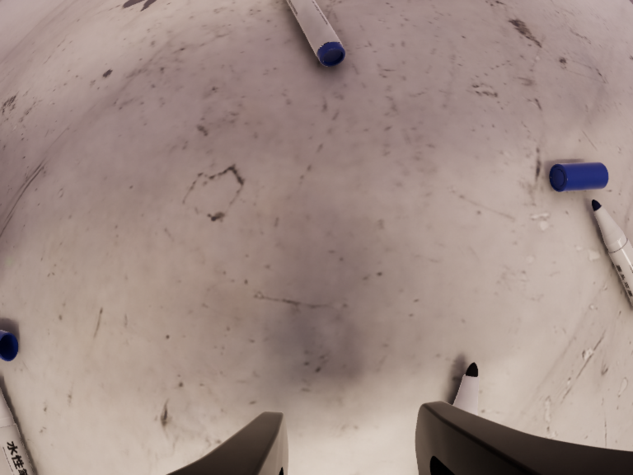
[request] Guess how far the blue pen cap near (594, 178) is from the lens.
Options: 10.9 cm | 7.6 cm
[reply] 10.9 cm
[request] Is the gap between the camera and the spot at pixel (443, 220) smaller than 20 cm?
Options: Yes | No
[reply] Yes
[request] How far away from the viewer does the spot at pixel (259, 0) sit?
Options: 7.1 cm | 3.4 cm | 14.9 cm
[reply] 14.9 cm
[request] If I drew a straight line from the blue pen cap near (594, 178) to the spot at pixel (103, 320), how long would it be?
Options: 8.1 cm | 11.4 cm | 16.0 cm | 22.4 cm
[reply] 22.4 cm
